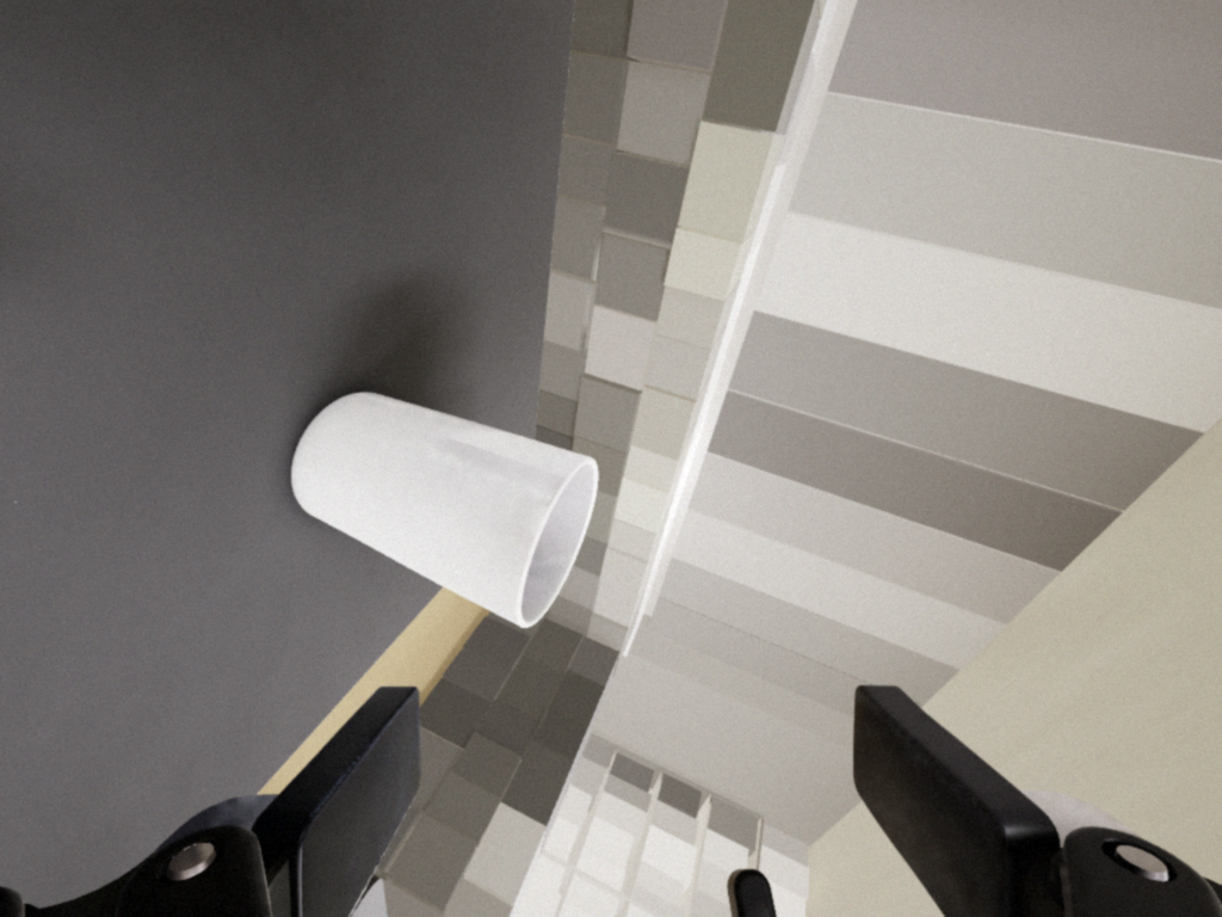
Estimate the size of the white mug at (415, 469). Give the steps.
Physical span ≈ 14.4 cm
Edges: (315, 417), (577, 553)
Span in pixels = sqrt((577 - 315)^2 + (553 - 417)^2) = 295 px
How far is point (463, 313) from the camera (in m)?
0.31
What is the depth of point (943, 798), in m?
0.07
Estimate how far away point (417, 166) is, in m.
0.24
